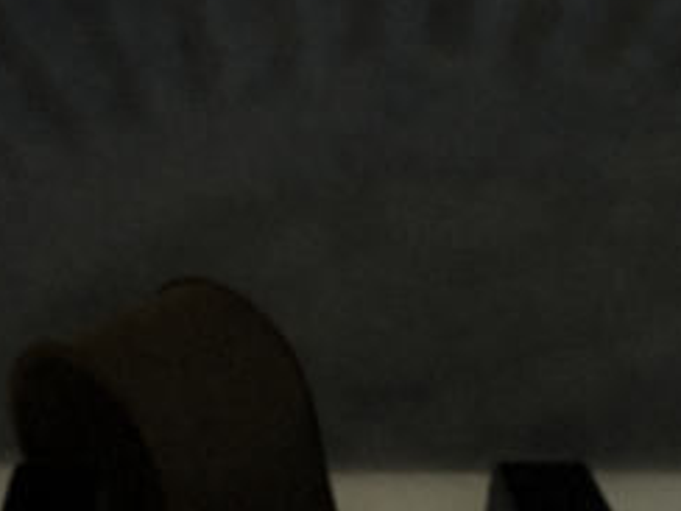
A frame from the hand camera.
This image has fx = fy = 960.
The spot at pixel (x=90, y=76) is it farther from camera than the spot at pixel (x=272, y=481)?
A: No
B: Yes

B: Yes

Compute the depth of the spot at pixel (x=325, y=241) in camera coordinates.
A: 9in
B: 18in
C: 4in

C: 4in

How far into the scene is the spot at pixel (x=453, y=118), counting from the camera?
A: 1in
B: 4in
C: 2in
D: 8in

B: 4in

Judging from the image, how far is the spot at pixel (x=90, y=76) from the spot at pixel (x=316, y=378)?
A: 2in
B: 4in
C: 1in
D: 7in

A: 2in

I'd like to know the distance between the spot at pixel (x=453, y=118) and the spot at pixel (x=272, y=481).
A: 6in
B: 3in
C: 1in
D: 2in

D: 2in

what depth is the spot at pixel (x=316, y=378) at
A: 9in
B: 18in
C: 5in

C: 5in

